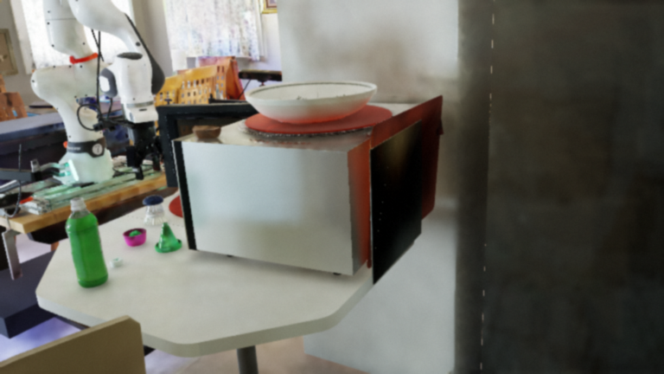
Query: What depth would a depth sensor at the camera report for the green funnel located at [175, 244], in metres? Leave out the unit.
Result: 1.43
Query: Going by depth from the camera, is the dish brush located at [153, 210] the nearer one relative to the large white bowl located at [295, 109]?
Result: no
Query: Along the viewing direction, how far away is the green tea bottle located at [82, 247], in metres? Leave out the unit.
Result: 1.21
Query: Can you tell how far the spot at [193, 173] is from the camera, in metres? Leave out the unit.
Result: 1.28
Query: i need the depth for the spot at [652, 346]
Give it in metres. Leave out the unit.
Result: 1.47
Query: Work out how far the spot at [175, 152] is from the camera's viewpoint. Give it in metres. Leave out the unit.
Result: 1.29
